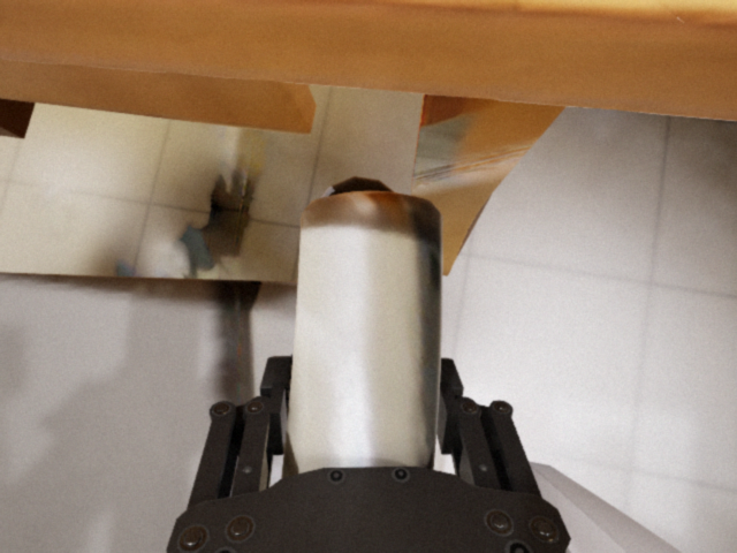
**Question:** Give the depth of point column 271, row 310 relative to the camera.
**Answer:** 355 mm

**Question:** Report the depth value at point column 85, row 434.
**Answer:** 359 mm

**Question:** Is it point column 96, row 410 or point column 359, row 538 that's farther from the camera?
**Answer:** point column 96, row 410

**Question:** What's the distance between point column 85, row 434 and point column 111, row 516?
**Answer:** 64 mm

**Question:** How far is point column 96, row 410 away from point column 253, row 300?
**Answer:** 150 mm

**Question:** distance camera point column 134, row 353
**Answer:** 364 mm

